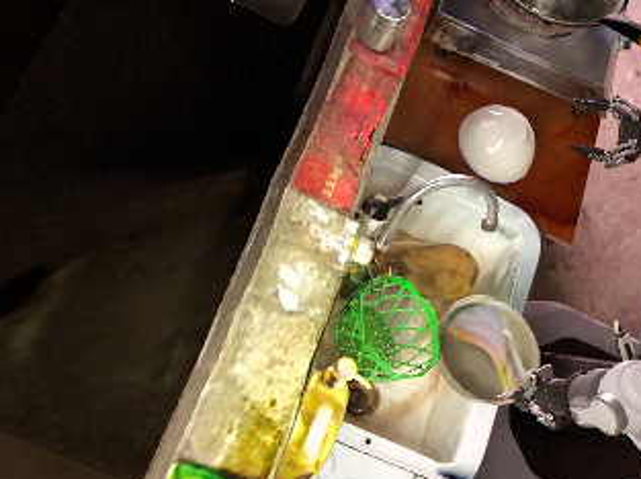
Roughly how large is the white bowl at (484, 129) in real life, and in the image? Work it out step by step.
Physical size: about 13.5 cm
Edges: (496, 104), (496, 182)
Size in the image = 182 - 104 = 78 px
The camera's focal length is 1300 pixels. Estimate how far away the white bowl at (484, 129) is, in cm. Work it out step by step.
Depth = focal length * physical size / size in the image = 1300 * 13.5 / 78 = 225.0 cm
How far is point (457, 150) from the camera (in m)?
2.26
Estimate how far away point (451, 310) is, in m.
1.97
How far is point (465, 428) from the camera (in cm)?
202.5
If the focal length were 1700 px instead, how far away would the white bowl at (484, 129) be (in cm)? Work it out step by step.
Depth = focal length * physical size / size in the image = 1700 * 13.5 / 78 = 294.2 cm
